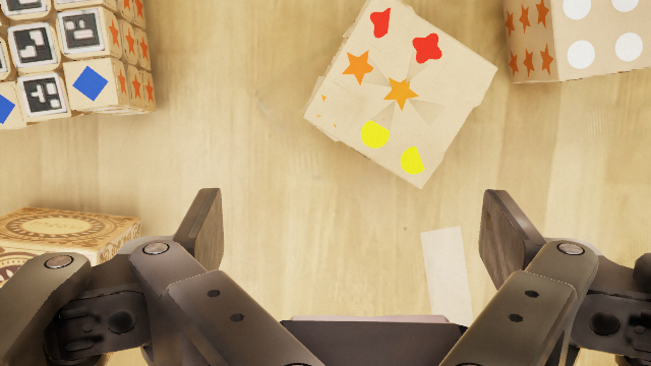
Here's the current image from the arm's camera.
**Question:** Tell me whether the jaws would still fall short of the wooden cube @ 410,126 once pushed 2.6 inches along their axis.
**Answer:** No.

**Question:** Say whether the point at 249,28 is less than 3 inches from the pincer tips.
**Answer:** No.

**Question:** remaining end effector advance to the point at 492,86? Tell me briefly.
**Answer:** Still 4.3 inches.

**Question:** Is the point at 303,178 inside 6 inches of the manipulator's finger tips?
**Answer:** Yes.

**Question:** For the wooden cube @ 410,126, what's the left/right correction for the gripper? Tell me briefly.
**Answer:** From here, 1.0 inches to the right.

